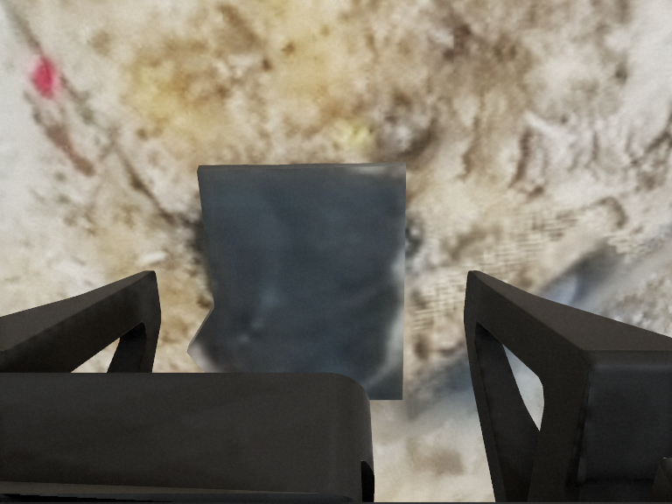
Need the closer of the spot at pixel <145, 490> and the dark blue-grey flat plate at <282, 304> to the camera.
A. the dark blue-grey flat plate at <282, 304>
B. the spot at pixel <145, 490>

B

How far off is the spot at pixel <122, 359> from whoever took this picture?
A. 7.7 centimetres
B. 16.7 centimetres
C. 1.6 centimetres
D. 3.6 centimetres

B

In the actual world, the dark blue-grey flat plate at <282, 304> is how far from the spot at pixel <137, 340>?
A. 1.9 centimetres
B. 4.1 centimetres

B

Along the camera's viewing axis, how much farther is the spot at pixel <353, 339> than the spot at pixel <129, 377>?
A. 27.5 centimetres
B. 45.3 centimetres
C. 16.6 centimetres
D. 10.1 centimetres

D

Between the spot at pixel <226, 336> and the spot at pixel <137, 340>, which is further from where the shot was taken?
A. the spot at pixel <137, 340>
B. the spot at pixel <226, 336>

B

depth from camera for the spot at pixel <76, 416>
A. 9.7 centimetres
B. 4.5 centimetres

A

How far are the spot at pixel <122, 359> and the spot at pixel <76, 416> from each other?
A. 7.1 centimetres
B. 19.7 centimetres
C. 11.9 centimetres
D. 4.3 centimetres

A

